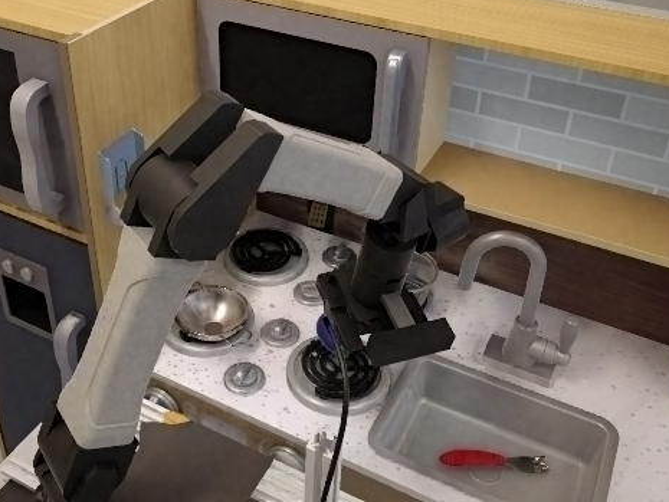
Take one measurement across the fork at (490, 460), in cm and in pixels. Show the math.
Actual span ≈ 12.3 cm
Edge pixels: (441, 455), (539, 465)
Apparent span = √((539 - 441)² + (465 - 455)²) = 99 px
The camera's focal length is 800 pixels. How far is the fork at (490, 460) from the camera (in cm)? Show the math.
Distance from the camera = focal length · actual span / apparent span = 800 · 12.3 / 99 = 99.4 cm
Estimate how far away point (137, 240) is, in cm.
66.0
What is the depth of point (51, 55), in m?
0.883
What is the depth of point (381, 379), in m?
1.015
